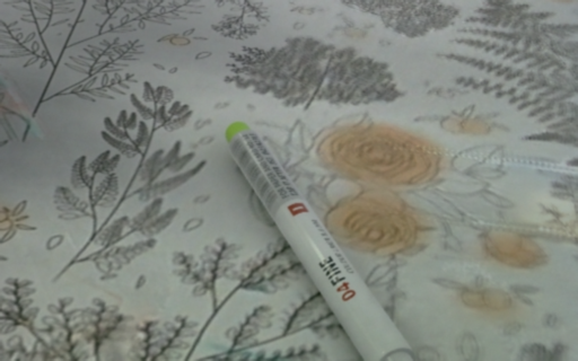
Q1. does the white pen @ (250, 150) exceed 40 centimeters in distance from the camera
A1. No.

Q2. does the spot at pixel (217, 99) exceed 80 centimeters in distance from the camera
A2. No.

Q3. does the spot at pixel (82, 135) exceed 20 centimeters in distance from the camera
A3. Yes.

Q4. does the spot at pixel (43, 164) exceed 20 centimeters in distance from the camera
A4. Yes.

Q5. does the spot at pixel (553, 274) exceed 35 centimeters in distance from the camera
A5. No.

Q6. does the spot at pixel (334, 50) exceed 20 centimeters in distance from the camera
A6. Yes.

